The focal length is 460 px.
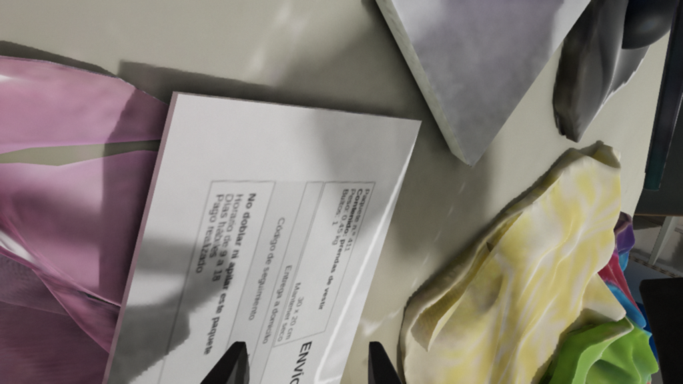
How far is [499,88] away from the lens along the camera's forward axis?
0.216m

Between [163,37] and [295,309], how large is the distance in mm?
108

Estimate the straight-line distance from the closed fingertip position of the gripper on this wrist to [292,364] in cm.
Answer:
6.5

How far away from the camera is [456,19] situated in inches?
6.69

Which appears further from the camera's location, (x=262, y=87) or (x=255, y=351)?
(x=255, y=351)

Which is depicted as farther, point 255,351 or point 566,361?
point 566,361

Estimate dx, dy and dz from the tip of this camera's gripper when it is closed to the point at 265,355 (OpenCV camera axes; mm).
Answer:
(-19, 14, 41)

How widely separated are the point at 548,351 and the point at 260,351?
0.396 meters

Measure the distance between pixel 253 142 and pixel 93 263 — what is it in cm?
5.1

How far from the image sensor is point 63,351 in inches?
13.29

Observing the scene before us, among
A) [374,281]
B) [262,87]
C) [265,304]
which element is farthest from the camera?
[374,281]

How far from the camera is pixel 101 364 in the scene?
326 millimetres

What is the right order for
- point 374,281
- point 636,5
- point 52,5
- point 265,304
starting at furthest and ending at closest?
point 636,5, point 374,281, point 265,304, point 52,5

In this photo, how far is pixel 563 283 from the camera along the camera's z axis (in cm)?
44.0

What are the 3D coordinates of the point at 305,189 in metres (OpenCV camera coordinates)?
(-0.012, -0.001, 0.152)

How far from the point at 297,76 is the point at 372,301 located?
0.135 m

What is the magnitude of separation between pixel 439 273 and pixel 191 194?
8.05 inches

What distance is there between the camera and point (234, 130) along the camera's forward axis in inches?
4.72

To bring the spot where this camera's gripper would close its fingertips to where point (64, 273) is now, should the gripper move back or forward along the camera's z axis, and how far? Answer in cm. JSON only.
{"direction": "back", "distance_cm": 2.0}

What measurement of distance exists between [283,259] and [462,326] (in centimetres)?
16.7

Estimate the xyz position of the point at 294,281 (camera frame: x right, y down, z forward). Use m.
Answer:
(-0.017, 0.033, 0.169)

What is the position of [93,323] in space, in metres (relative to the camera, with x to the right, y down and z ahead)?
(-0.068, 0.036, 0.127)

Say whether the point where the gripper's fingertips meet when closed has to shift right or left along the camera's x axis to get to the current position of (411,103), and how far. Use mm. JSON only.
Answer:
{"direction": "right", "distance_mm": 39}

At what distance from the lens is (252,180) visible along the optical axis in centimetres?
13.2

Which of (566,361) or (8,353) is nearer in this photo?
(8,353)

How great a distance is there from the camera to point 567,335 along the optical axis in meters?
0.485

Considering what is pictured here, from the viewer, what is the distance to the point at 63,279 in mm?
116
